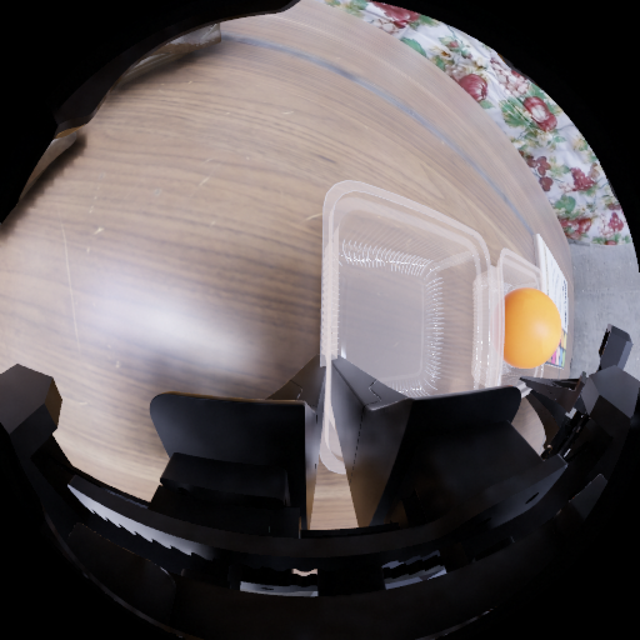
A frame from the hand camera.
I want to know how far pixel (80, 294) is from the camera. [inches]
I'd say 3.3 in.
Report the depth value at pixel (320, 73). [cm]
13.8 cm, roughly.
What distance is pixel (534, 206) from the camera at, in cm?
Depth: 31.9 cm.
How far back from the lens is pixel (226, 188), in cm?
11.5 cm from the camera.
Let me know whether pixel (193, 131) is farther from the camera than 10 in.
no
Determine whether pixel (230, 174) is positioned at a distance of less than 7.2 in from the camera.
yes
